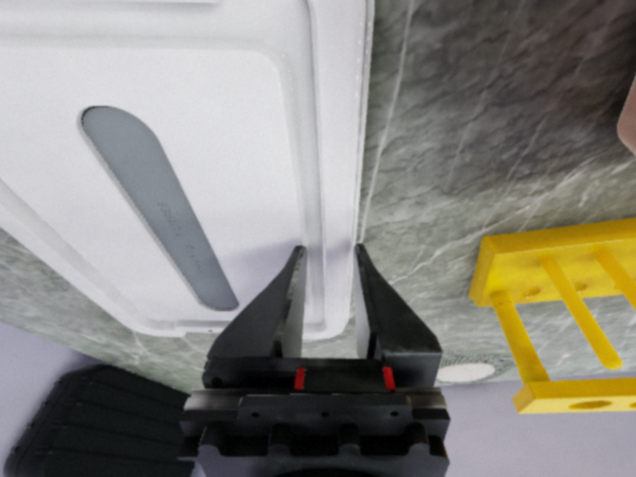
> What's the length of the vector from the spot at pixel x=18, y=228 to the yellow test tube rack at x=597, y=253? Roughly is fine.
The distance from the spot at pixel x=18, y=228 to the yellow test tube rack at x=597, y=253 is 36cm.
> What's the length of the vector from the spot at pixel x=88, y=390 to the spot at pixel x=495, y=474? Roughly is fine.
The distance from the spot at pixel x=88, y=390 to the spot at pixel x=495, y=474 is 54cm.
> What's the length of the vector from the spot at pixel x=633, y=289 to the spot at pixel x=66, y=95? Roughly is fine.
The distance from the spot at pixel x=633, y=289 to the spot at pixel x=66, y=95 is 29cm.
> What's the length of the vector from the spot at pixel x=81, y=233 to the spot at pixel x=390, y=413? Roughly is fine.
The distance from the spot at pixel x=81, y=233 to the spot at pixel x=390, y=413 is 20cm.
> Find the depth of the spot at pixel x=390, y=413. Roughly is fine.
From the viewpoint of this photo, the spot at pixel x=390, y=413 is 8cm away.
